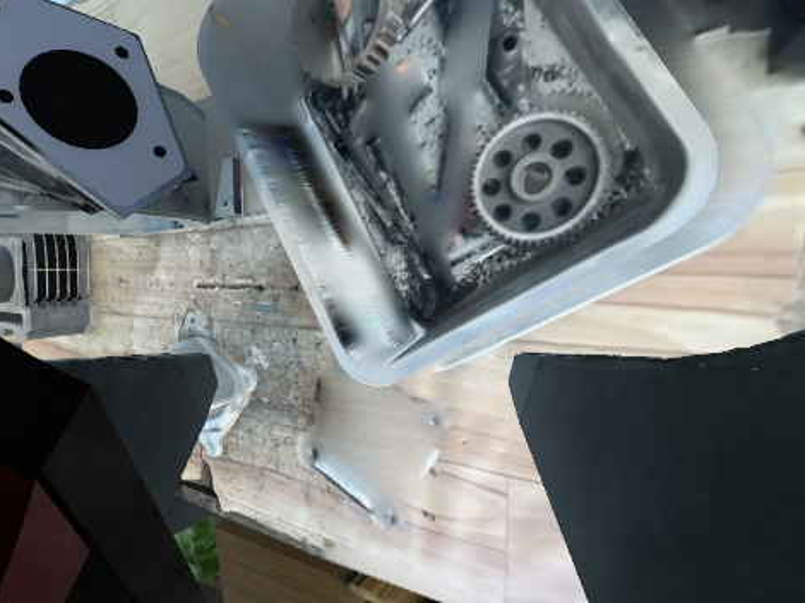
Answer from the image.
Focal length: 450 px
- Project the fingertip-to-gear wheel at pixel column 492, row 187 vector onto the approach axis: how long is it?
- Roughly 143 mm
- Does the hand's line of travel pass the gear wheel at pixel column 492, row 187 at a distance of 40 mm or less? Write 1 for yes and 0 for no.
- 0
- Can you tell how far the spot at pixel column 372, row 328 is from the camera?
- Roughly 283 mm
- Along the approach vector, what's the offset from the TCP to the spot at pixel column 345, row 0?
- Roughly 253 mm
- By how much, and which way, is the spot at pixel column 345, row 0 off to the side of the gripper?
- 17 mm left
